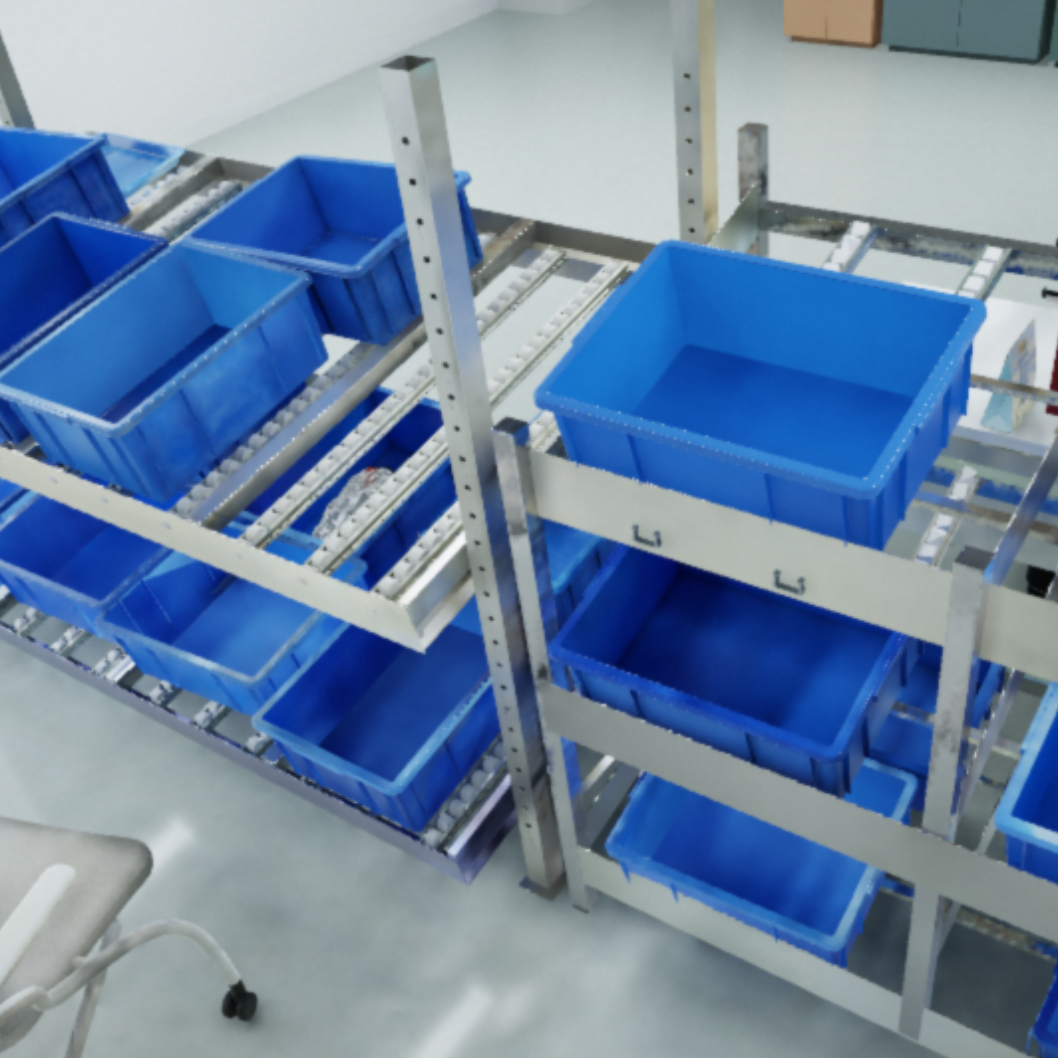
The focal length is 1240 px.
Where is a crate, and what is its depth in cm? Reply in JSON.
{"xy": [130, 349], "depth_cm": 234.3}
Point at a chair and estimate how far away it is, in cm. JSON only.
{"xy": [64, 889], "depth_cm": 166.1}
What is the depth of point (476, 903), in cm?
239.3
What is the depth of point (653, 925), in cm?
232.4
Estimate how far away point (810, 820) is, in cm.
179.2
